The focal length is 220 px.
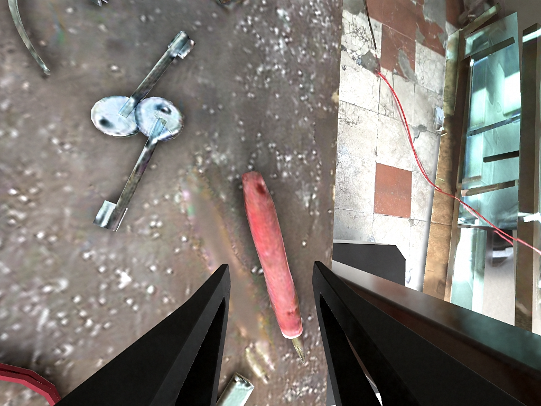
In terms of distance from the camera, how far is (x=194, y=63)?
150 millimetres

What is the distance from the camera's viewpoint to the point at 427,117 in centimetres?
150.9

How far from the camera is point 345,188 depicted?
121.7 cm

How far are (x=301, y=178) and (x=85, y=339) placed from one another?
0.166 meters

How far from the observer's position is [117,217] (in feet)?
0.403

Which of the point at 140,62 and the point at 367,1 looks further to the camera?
the point at 367,1

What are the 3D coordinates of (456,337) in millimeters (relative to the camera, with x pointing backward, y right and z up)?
(-86, 72, -52)

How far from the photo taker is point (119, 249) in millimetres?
128

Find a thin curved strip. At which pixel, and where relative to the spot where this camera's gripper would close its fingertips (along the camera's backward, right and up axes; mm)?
(12, 7), offset (-3, -132, 134)

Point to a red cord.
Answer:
(5, 372)

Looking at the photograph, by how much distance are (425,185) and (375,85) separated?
0.721m

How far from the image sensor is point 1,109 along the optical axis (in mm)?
113

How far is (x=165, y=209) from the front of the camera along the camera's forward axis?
0.453 ft

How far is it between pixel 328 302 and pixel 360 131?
137.6 cm

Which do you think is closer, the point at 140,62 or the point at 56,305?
the point at 56,305

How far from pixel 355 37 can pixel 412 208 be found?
110.0 cm

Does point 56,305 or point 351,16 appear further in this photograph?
point 351,16

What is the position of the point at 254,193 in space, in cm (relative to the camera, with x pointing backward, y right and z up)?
(-14.0, -1.0, 0.6)

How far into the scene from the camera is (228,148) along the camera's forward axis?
6.10 inches

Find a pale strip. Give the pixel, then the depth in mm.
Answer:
(241, 393), 142 mm
